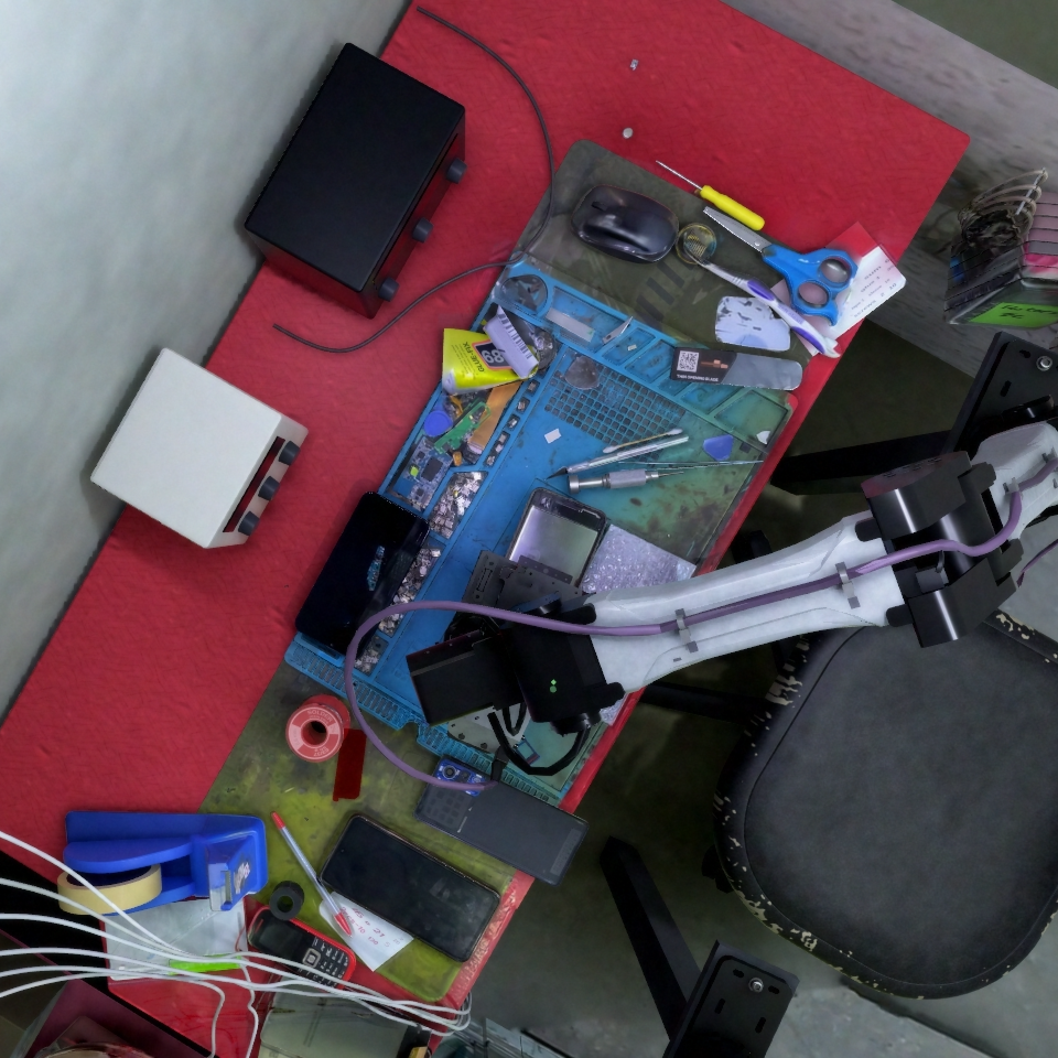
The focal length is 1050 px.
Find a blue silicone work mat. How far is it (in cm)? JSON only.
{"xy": [652, 407], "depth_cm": 99.3}
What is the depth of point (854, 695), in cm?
117.1
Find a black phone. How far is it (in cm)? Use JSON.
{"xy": [464, 906], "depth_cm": 100.2}
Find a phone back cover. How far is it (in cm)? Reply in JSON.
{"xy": [537, 838], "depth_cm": 100.5}
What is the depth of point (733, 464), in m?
0.987
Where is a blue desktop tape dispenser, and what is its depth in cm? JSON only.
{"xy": [197, 868], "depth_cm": 99.1}
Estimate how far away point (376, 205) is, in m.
0.885
